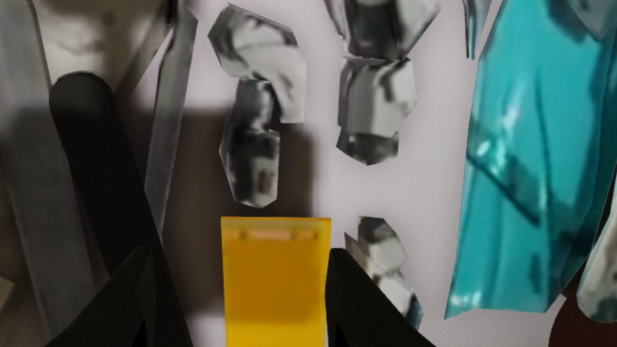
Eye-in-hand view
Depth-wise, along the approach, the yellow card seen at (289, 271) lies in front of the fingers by two inches.
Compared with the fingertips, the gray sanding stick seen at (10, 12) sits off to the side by three inches to the left.
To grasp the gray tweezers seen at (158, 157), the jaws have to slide left.
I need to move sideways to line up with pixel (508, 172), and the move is three inches to the right.
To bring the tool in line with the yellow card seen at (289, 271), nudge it right.
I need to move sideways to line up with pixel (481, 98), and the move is three inches to the right.
